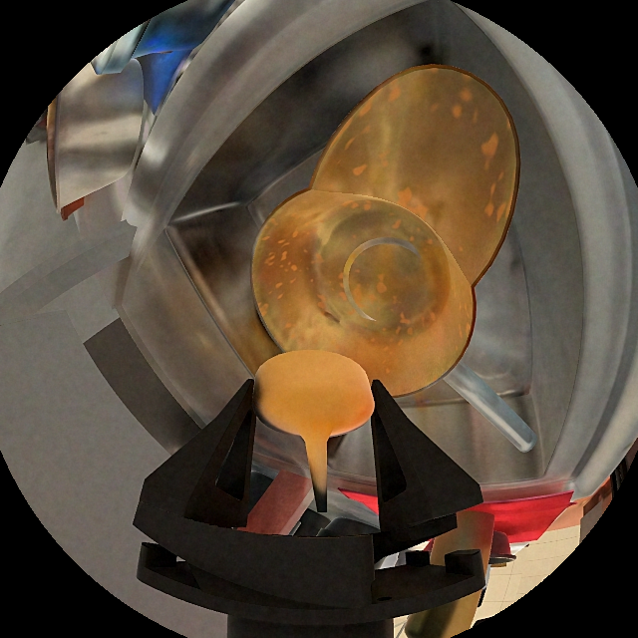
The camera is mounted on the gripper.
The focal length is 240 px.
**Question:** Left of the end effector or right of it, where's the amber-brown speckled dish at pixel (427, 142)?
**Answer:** In this image, the amber-brown speckled dish at pixel (427, 142) sits on the gripper's right.

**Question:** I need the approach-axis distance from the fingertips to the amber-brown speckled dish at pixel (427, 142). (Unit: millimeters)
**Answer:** Along the tool axis, the amber-brown speckled dish at pixel (427, 142) sits beyond the tool tip by 84 mm.

